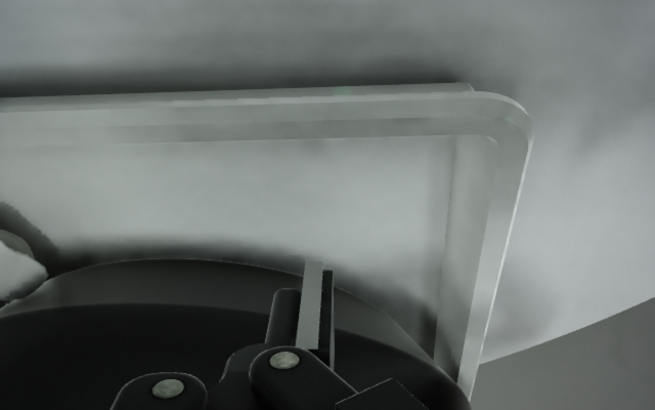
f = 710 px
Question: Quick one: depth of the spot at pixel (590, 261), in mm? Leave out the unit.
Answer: 282

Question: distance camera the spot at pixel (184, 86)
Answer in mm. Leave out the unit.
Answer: 205

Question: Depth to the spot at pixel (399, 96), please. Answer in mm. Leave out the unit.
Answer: 175

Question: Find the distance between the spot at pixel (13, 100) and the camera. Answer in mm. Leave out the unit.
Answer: 205

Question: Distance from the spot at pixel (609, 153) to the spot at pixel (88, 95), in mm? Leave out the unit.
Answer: 159

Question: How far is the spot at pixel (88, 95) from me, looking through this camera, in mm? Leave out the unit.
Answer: 204

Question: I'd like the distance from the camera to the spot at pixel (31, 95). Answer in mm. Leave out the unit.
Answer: 211

